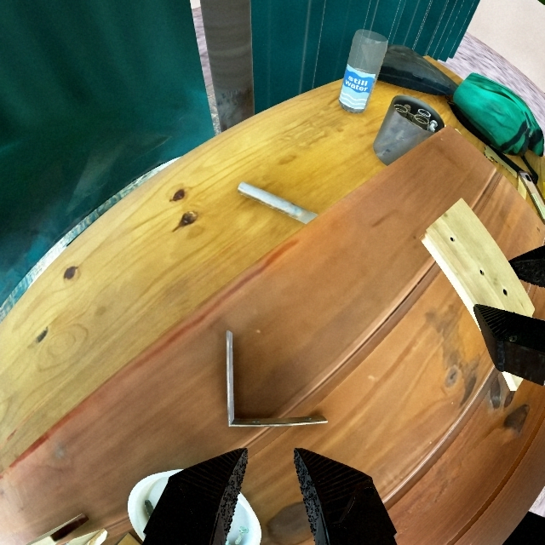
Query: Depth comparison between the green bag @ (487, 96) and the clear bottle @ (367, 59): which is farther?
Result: The more distant is the green bag.
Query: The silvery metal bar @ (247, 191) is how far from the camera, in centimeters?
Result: About 40.7 cm.
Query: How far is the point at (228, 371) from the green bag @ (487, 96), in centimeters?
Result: It comes to 90.3 cm.
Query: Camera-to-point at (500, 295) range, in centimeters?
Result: I'd say 15.0 cm.
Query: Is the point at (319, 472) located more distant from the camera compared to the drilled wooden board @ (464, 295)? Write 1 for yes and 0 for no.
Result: 0
